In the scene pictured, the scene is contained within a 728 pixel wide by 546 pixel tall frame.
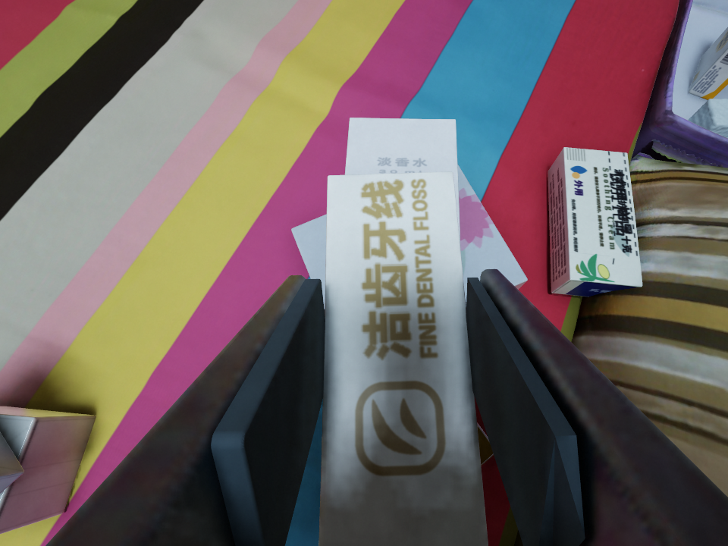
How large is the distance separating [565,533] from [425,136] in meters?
0.13

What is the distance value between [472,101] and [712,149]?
0.14 m

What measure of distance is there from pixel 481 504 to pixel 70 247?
0.24 metres

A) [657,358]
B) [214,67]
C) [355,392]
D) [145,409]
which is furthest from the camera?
[214,67]

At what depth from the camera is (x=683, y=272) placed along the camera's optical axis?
0.15 m

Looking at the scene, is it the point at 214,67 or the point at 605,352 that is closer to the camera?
the point at 605,352

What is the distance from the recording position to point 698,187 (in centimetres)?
17.3

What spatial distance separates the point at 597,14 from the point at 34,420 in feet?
1.22

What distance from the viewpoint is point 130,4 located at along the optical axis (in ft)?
0.92

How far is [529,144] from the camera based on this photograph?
214 millimetres

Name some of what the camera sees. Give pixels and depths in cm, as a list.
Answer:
- small cube box (49, 447): 16.1 cm
- dental floss box (389, 404): 7.2 cm

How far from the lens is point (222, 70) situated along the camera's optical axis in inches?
9.77

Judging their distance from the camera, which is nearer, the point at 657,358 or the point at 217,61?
the point at 657,358

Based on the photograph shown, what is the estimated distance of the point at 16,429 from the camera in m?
0.15

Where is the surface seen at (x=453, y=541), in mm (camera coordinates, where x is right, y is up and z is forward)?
(16, -46, 64)

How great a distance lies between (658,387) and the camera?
0.14 meters

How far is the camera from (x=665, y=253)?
6.26 inches

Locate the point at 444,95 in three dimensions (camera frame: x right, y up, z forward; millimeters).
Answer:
(51, 110, 230)
